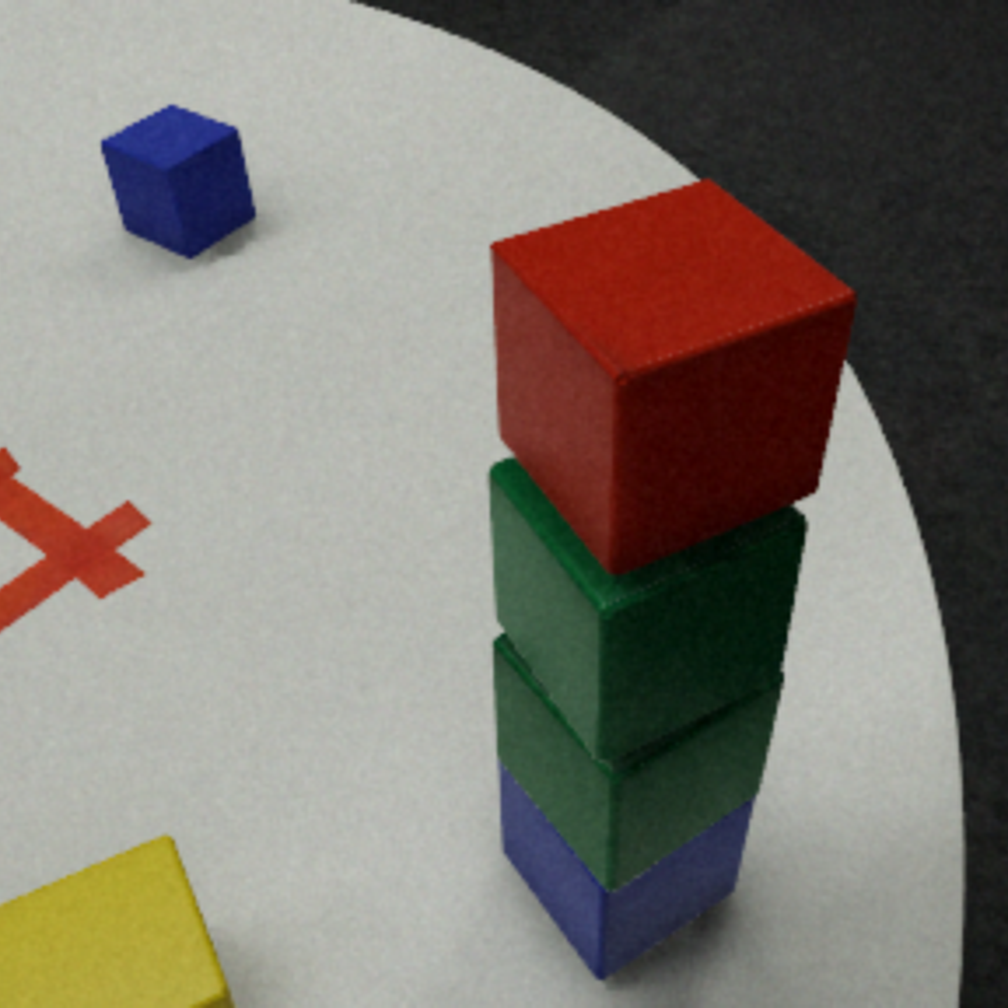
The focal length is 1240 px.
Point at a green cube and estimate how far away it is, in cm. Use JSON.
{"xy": [719, 610], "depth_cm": 25.0}
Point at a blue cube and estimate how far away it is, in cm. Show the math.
Location: (166, 155)
Endpoints: (161, 109), (201, 251)
Apparent span = sqrt((201 - 161)**2 + (251 - 109)**2) = 148 px
True span ~ 7.3 cm
Depth = focal length * true span / apparent span = 1240 * 7.3 / 148 = 61.2 cm
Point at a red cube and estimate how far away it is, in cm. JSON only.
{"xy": [726, 320], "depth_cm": 21.3}
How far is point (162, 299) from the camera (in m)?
0.58
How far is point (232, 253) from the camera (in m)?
0.60
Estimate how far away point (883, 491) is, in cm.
47.2
